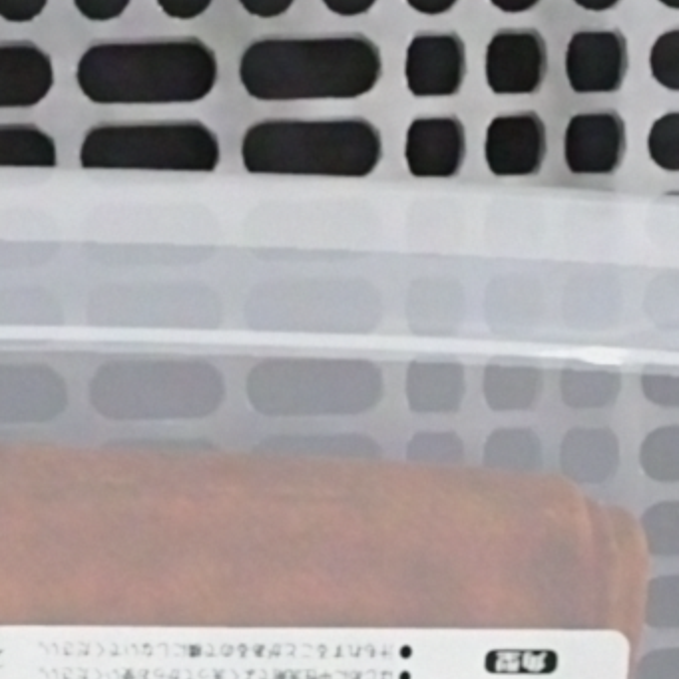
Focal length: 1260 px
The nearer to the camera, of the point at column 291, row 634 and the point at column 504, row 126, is the point at column 291, row 634.
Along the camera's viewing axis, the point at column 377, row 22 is 23.4 centimetres out.
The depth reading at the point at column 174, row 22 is 23.0 centimetres.
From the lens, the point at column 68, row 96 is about 22.9 centimetres away.
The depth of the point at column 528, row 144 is 24.8 centimetres.
